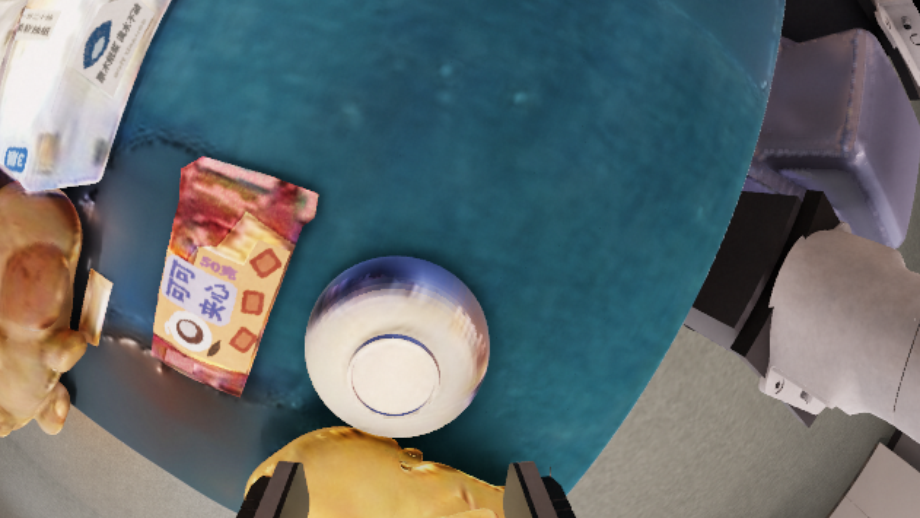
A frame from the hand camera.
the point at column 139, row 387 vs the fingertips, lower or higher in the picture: Higher
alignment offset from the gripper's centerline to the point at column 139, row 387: Left: 22.9 cm and down: 6.8 cm
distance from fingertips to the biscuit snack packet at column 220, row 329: 18.5 cm
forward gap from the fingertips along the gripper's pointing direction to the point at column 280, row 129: 15.7 cm
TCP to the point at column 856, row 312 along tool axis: 4.9 cm
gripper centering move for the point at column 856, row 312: Right: 31.7 cm and up: 3.1 cm
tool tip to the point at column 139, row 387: 28.6 cm
